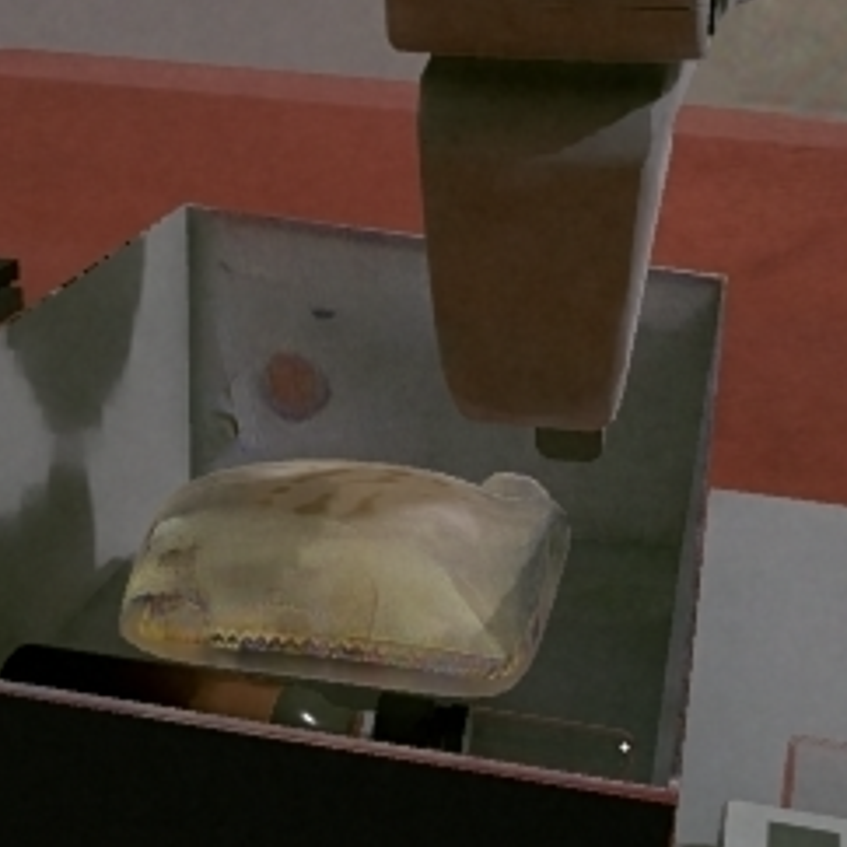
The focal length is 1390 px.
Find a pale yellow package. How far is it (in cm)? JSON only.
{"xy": [337, 565], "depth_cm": 48.5}
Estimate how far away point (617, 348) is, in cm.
28.0
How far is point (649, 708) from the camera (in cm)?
50.0
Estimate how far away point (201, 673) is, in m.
0.463
